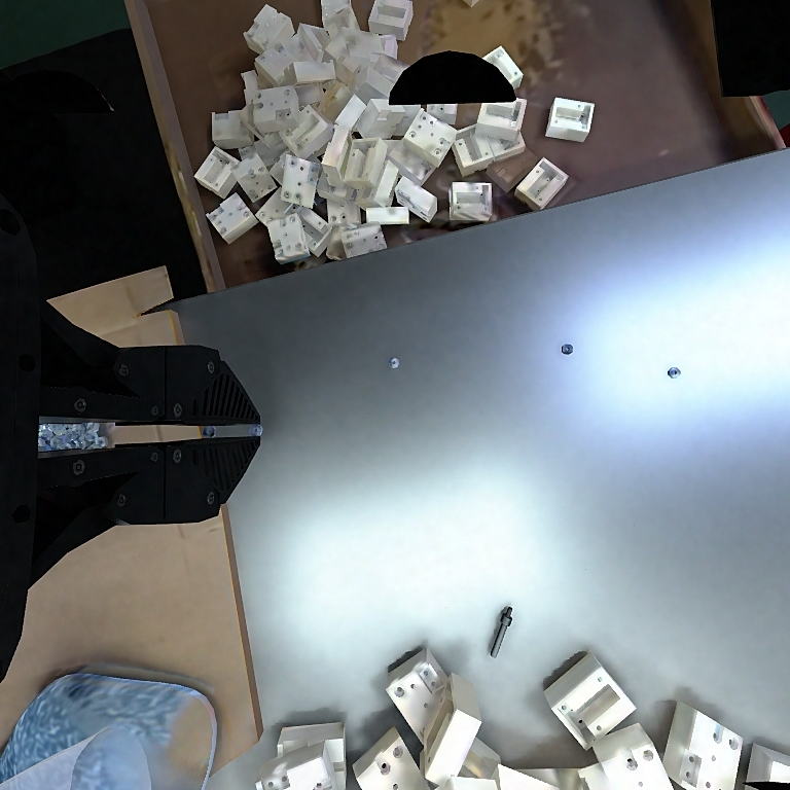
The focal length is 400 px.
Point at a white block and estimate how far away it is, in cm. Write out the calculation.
Position in the image: (232, 217)
Opposite edges: (217, 229), (247, 206)
Size in pixels = √((247 - 217)² + (229 - 206)²) = 38 px
Real size ≈ 3.4 cm
Depth = focal length · real size / size in pixels = 400 · 3.4 / 38 = 35.8 cm
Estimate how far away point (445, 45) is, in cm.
37.8
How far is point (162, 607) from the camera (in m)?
0.228
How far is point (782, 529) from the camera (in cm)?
22.6
